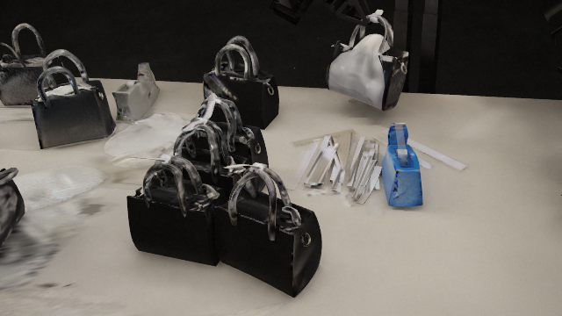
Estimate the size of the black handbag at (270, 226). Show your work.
Real size ~ 21.4 cm
Edge pixels: (224, 204), (321, 251)
Size in the image = sqrt((321 - 224)**2 + (251 - 204)**2) = 108 px
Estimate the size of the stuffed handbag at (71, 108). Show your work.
Real size ~ 26.3 cm
Edge pixels: (59, 49), (79, 142)
Size in the image = sqrt((79 - 59)**2 + (142 - 49)**2) = 95 px
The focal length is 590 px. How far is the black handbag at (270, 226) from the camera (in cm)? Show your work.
Distance from the camera = focal length * real size / size in the image = 590 * 21.4 / 108 = 116.9 cm
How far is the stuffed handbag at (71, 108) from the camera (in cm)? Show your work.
Distance from the camera = focal length * real size / size in the image = 590 * 26.3 / 95 = 163.3 cm
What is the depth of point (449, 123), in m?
1.633
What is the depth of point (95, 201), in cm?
143.4
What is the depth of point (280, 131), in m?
1.655
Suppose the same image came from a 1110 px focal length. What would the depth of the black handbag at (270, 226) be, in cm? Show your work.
Distance from the camera = focal length * real size / size in the image = 1110 * 21.4 / 108 = 219.9 cm
